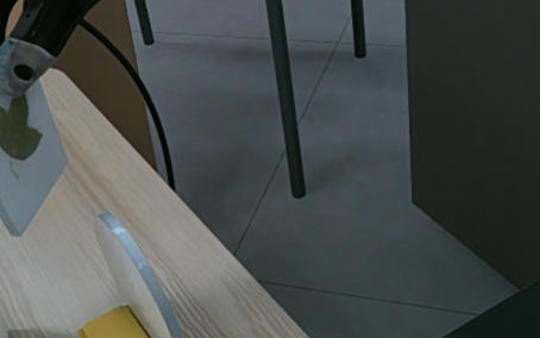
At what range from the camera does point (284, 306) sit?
1.555m

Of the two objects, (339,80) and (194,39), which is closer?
(339,80)

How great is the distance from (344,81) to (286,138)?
17.07 inches

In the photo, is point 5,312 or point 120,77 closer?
point 5,312

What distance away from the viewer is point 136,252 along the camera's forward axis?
1.421 feet

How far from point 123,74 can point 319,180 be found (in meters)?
0.491

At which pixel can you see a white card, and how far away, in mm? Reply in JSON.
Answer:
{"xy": [14, 139], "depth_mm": 447}

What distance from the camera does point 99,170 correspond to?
652 mm

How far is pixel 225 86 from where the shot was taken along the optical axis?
211.8 cm

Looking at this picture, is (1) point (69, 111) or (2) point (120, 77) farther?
(2) point (120, 77)

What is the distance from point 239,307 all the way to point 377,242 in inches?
44.85

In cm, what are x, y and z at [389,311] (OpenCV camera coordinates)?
(19.6, 23.3, 152.0)

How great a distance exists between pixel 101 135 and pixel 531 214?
0.838 metres

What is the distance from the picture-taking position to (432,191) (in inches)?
61.86

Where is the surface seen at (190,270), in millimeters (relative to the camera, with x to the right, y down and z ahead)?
(-48, 62, 561)

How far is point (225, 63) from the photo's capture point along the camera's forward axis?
86.49 inches

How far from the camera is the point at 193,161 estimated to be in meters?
1.905

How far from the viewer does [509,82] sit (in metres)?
1.264
